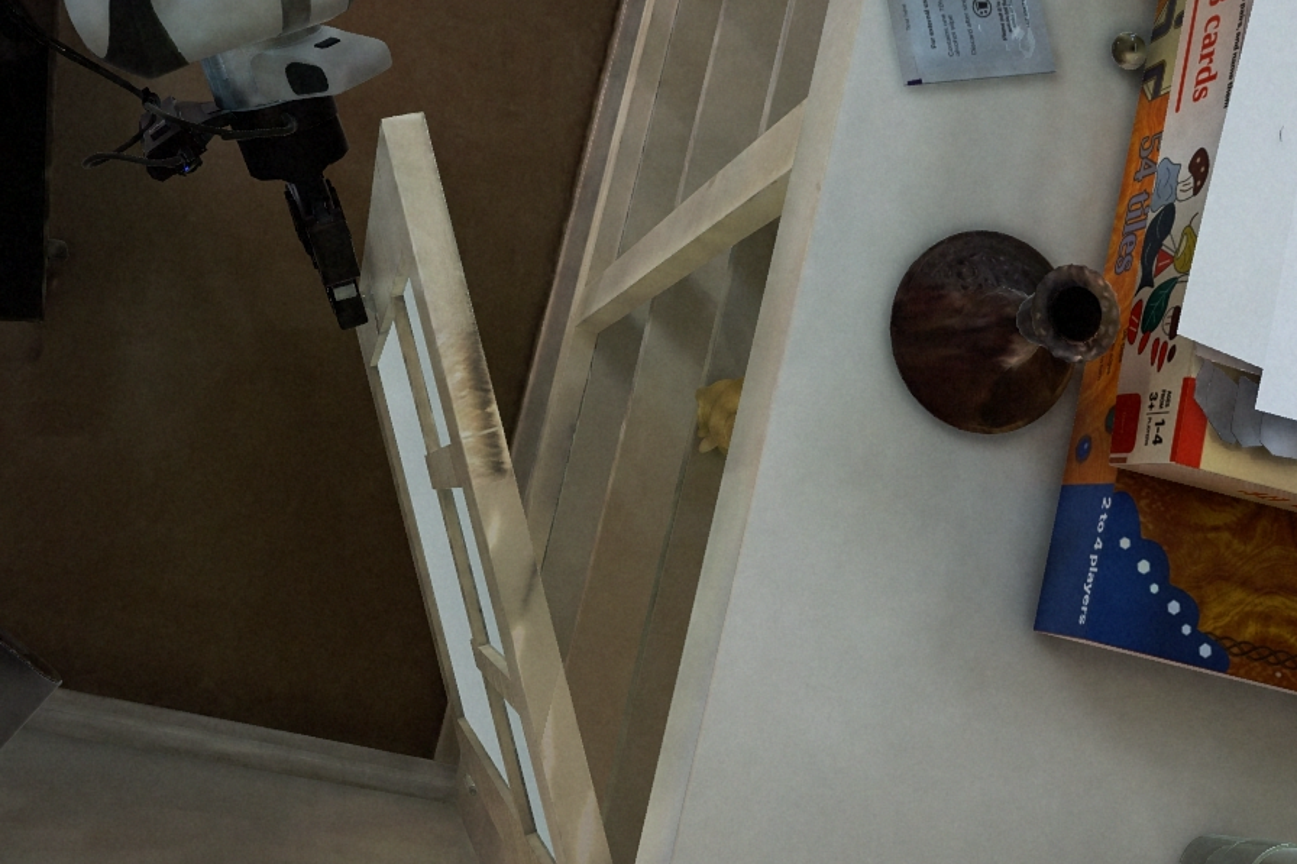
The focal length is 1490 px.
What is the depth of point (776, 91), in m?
1.096
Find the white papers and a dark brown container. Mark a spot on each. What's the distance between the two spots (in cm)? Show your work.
White papers: at (1291, 104), depth ≈ 61.3 cm
Dark brown container: at (1019, 310), depth ≈ 64.1 cm
Difference in the image plane ≈ 13.6 cm
Depth difference = 64.1 - 61.3 = 2.8 cm
Straight-line distance = √(difference in the image plane² + depth difference²) = √(13.6² + 2.8²) = 13.9 cm
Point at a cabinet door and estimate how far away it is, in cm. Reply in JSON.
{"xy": [478, 569], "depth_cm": 92.6}
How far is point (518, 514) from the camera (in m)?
0.741
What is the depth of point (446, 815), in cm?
148.9
